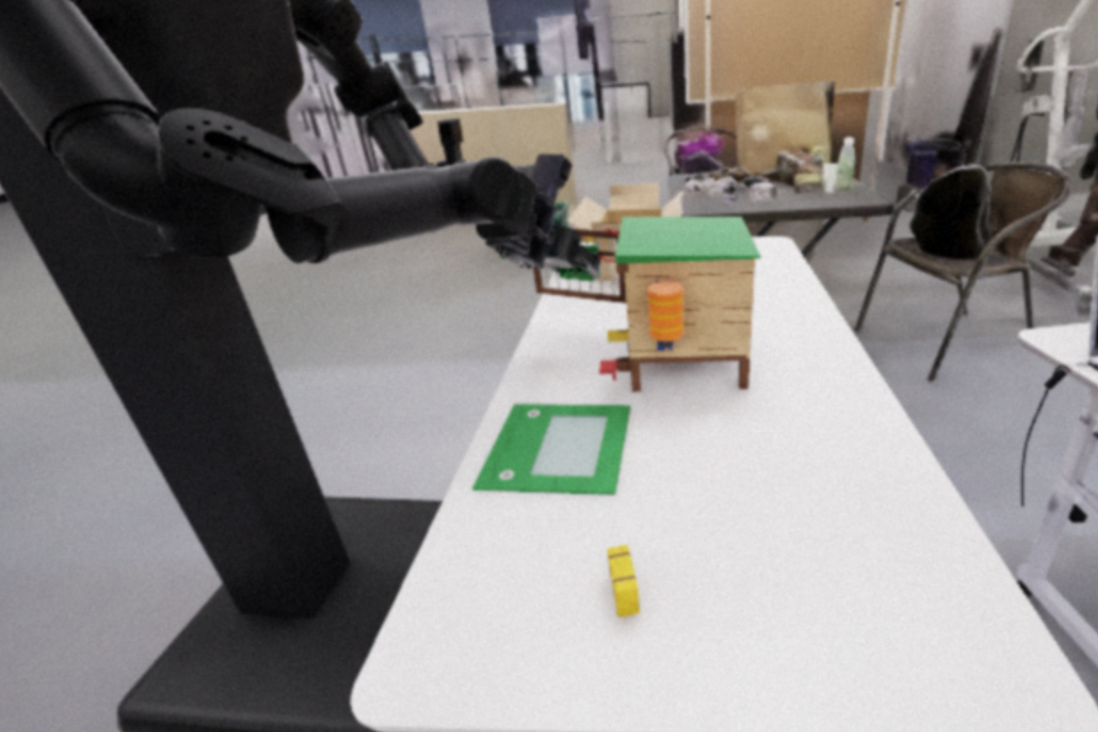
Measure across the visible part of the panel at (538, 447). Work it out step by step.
Physical size ≈ 17.5 cm
Edges: (492, 446), (623, 450)
Size in pixels = √((623 - 492)² + (450 - 446)²) = 131 px
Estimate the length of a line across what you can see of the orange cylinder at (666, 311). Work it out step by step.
Physical size ≈ 8.0 cm
Edges: (666, 280), (666, 340)
Size in pixels = 340 - 280 = 60 px
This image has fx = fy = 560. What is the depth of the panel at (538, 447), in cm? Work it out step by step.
Depth = focal length × physical size / size in pixels = 560 × 17.5 / 131 = 74.8 cm
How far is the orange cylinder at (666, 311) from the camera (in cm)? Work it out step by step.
Depth = focal length × physical size / size in pixels = 560 × 8.0 / 60 = 74.7 cm
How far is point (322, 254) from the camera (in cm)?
54.5
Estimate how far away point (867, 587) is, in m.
0.525
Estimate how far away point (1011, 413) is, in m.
2.008
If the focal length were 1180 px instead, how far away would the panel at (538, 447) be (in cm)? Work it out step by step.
Depth = focal length × physical size / size in pixels = 1180 × 17.5 / 131 = 157.6 cm
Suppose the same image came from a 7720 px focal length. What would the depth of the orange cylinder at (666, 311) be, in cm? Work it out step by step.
Depth = focal length × physical size / size in pixels = 7720 × 8.0 / 60 = 1029.3 cm
